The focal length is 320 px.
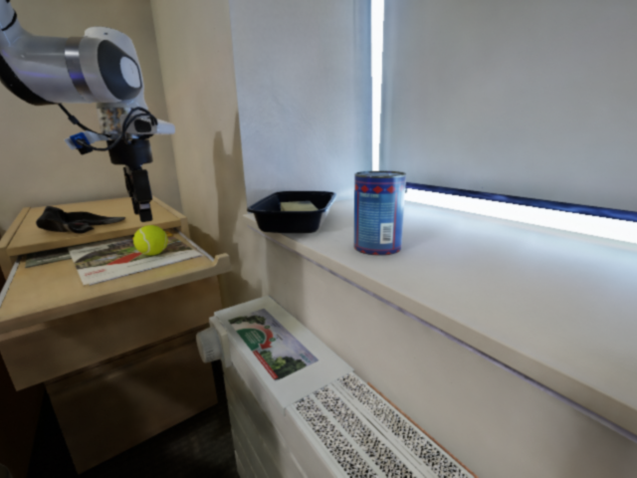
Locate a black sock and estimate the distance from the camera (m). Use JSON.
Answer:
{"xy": [79, 219], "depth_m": 0.872}

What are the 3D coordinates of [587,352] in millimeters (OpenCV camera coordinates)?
(212, 89, 245)

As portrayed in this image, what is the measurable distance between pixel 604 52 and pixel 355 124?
1.647ft

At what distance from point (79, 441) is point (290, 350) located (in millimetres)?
763

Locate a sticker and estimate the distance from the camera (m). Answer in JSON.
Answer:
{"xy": [278, 356], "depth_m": 0.511}

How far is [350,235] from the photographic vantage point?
556mm

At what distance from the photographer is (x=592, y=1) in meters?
0.467

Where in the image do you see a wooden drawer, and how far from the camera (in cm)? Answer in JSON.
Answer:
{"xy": [59, 299], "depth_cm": 53.8}

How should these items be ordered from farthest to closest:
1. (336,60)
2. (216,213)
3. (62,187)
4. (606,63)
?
(62,187) → (216,213) → (336,60) → (606,63)

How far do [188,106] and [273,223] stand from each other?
660 mm

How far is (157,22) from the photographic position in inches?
44.47

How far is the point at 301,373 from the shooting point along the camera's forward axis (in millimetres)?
470

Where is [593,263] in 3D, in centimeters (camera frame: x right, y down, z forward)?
(36.7, 3.3, 41.3)

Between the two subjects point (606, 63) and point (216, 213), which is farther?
point (216, 213)

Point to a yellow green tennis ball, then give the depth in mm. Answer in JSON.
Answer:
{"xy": [150, 242], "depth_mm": 684}

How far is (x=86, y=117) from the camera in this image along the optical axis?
1143 millimetres

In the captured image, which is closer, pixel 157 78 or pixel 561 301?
pixel 561 301

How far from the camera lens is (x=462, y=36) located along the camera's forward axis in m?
0.638

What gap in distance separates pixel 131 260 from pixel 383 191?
568 mm

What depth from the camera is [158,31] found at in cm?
114.2

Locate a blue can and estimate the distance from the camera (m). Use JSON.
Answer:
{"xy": [370, 187], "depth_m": 0.431}

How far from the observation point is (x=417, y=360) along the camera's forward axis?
36.2cm

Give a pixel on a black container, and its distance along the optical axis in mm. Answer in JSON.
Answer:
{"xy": [314, 219], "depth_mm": 556}
